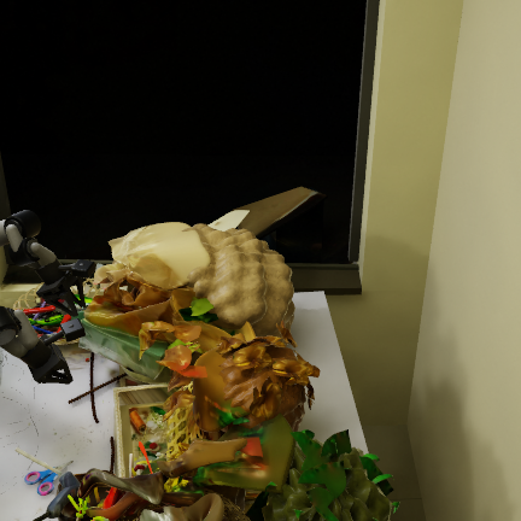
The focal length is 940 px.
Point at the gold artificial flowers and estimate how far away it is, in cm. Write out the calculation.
Position in the image: (256, 378)
Edge pixels: (171, 377), (319, 375)
Apparent size = sqrt((319 - 171)^2 + (377 - 375)^2) = 148 px
Actual size: about 33.5 cm
Distance = focal length * actual size / apparent size = 940 * 33.5 / 148 = 212.8 cm
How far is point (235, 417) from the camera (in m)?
1.995
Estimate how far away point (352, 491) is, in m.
1.819
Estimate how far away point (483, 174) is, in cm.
220.6
